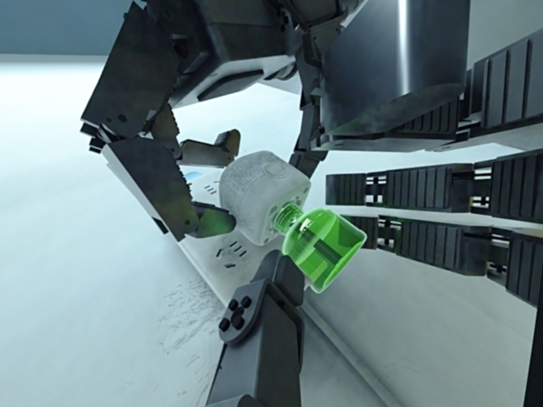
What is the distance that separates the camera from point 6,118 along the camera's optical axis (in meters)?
0.38

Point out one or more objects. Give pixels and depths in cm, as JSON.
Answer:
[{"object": "power strip cable", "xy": [339, 345], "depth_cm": 11.8}, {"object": "green liquid bottle", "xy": [315, 233], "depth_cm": 8.7}, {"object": "white mosquito repellent heater", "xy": [272, 180], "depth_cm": 10.0}]

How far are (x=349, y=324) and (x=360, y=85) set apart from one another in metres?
0.17

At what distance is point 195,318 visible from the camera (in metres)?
0.14

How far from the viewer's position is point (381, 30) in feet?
0.11

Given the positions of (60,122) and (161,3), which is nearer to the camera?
(161,3)

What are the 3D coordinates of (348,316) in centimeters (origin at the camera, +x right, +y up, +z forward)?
(6.7, -9.7, 14.3)

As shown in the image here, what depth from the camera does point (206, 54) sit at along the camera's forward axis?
92 millimetres

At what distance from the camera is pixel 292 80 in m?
0.76

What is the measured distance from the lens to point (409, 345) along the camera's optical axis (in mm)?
131

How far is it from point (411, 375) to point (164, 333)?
0.605 ft

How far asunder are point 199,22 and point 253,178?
8.5cm

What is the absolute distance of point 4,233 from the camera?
0.18 metres

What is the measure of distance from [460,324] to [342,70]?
0.23 metres

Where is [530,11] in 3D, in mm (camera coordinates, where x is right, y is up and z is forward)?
(561, 417, 356)

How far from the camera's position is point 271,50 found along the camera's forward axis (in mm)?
116

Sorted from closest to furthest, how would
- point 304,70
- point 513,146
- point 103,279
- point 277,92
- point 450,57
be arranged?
point 450,57, point 304,70, point 103,279, point 513,146, point 277,92

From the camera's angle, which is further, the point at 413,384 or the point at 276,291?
the point at 413,384
